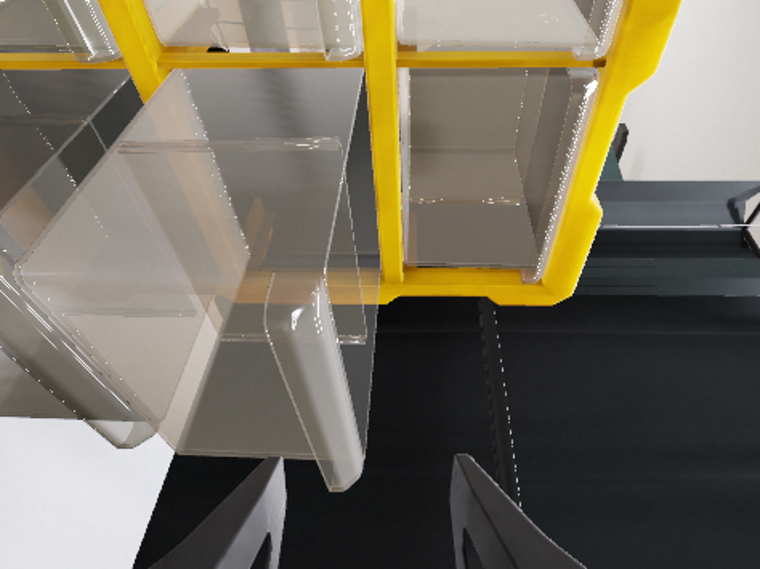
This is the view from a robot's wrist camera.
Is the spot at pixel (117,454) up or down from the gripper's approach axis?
down

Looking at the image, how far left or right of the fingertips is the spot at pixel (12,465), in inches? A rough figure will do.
left: 8 inches

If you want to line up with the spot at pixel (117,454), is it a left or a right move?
left

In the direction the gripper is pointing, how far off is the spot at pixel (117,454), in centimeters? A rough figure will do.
~20 centimeters

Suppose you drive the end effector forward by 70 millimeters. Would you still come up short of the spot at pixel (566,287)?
yep

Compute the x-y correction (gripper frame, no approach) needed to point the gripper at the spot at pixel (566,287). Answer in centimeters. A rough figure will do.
right: 11 centimeters, then down: 3 centimeters

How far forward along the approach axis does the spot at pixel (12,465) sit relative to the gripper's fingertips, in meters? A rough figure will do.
~0.13 meters

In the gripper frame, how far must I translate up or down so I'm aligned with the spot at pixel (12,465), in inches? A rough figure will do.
down: 4 inches

